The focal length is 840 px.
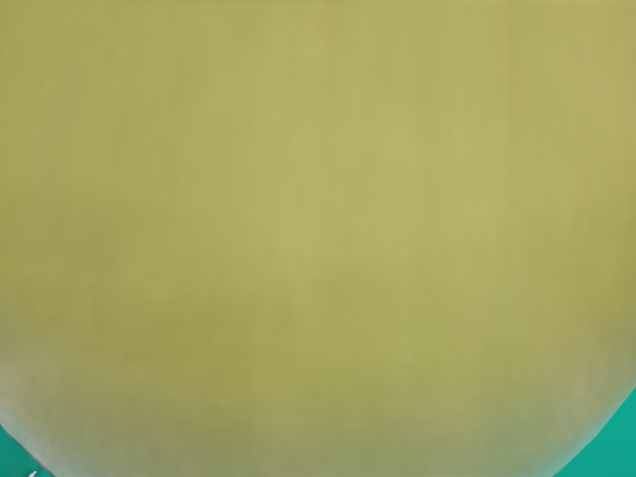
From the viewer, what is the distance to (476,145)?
3.5 centimetres

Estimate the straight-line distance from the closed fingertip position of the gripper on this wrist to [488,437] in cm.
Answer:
5.3

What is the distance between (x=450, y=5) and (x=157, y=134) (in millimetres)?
13

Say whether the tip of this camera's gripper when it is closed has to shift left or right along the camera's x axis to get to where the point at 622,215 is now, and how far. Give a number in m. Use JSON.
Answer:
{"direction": "right", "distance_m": 0.017}

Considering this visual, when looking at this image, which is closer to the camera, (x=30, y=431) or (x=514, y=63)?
(x=514, y=63)

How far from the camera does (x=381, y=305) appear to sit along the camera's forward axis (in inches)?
1.55

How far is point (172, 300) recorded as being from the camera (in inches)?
1.58

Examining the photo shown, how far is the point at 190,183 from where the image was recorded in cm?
3.6

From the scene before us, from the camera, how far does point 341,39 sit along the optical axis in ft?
0.10

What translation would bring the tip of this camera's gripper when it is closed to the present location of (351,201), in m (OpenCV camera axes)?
(0.003, 0.010, -0.060)

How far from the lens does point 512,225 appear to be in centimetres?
3.8

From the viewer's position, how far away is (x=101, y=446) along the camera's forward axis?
0.05 m

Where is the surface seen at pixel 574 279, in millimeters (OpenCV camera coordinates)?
(13, 2, 42)

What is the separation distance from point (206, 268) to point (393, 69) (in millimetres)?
12

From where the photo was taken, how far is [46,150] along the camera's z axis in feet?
0.12

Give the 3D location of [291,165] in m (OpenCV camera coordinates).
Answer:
(-0.001, -0.003, 0.035)

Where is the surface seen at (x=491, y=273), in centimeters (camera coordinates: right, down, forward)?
(0.8, 0.2, 3.9)

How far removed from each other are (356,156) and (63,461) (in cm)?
3.6

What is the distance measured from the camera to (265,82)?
33 millimetres

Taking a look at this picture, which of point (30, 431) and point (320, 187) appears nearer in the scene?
point (320, 187)

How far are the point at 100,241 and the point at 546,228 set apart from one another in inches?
0.81

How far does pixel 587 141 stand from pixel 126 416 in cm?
2.8

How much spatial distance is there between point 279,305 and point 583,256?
0.01 m
